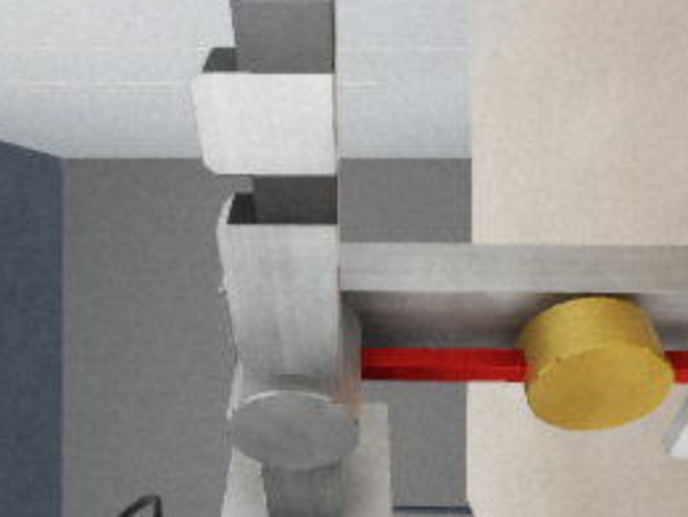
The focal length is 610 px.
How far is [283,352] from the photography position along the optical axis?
8.3cm

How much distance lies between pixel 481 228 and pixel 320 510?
0.456 m

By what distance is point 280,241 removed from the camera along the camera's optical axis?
0.230 ft

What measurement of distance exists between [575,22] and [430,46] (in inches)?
65.81

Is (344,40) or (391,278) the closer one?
(391,278)

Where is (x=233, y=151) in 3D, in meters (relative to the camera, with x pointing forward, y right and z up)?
(0.062, -0.011, 0.011)

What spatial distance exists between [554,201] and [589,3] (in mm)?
100

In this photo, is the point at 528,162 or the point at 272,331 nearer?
the point at 272,331

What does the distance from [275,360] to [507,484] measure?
397 millimetres

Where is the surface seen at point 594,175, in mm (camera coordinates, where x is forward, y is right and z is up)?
(274, 112, 37)

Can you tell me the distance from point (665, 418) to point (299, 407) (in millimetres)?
174

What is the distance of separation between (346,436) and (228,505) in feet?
0.135

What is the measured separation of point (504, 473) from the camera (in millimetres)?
440

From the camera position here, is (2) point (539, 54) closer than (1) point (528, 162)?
Yes

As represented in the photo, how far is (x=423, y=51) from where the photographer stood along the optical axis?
1925 millimetres

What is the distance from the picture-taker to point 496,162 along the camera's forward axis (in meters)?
0.477

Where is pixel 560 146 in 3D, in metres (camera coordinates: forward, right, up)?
(0.321, 0.114, 0.059)

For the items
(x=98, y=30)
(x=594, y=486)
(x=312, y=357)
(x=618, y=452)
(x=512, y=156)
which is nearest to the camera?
(x=312, y=357)

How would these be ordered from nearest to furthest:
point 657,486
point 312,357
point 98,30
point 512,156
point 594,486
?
point 312,357
point 657,486
point 594,486
point 512,156
point 98,30

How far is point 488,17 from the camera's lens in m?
0.493

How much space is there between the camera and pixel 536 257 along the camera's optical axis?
0.104 meters

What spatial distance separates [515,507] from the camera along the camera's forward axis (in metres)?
0.411

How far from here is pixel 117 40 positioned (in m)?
1.840
